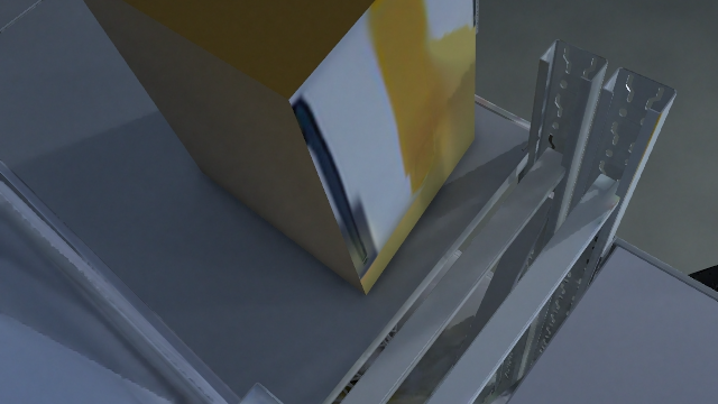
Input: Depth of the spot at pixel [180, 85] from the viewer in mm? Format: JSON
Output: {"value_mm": 442}
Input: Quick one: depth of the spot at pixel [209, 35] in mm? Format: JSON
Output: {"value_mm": 350}
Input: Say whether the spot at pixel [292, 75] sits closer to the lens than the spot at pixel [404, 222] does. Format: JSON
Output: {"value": true}
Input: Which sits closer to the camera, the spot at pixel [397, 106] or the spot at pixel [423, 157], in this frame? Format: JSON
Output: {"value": "spot at pixel [397, 106]"}
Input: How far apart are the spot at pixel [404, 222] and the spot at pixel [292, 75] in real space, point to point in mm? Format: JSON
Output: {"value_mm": 253}
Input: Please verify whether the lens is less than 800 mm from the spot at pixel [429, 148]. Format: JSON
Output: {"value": true}
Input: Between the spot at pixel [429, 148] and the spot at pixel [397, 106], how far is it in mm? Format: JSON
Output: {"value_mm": 98}
